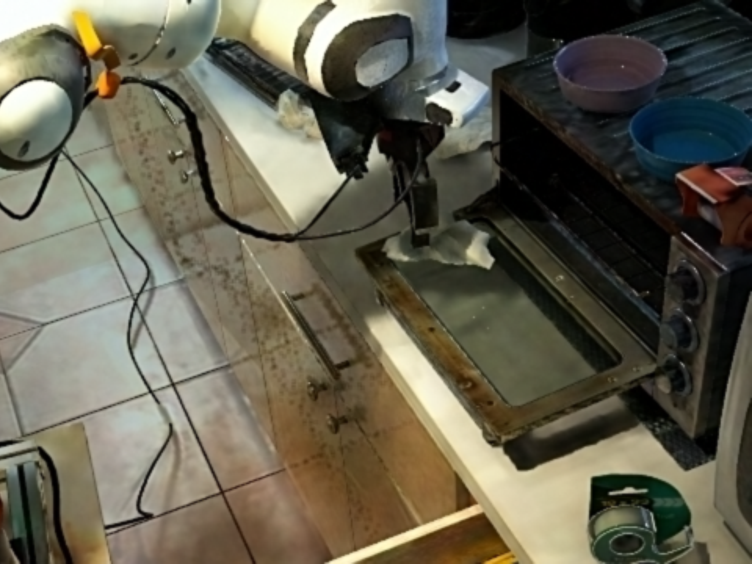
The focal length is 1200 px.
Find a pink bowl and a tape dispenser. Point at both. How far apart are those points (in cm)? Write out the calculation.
Pink bowl: pixel (607, 75), depth: about 133.1 cm
Tape dispenser: pixel (621, 533), depth: about 111.4 cm
Gap in the image plane: about 46.3 cm
Depth gap = 133.1 - 111.4 = 21.7 cm
Distance = sqrt(gap in the image plane^2 + depth gap^2) = sqrt(46.3^2 + 21.7^2) = 51.1 cm
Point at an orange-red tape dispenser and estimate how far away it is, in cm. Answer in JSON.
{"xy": [726, 193], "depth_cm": 104.5}
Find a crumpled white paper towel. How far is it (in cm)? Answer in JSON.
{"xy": [462, 242], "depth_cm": 139.8}
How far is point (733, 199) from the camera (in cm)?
104.2
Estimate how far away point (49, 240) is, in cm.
327.5
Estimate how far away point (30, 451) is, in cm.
154.1
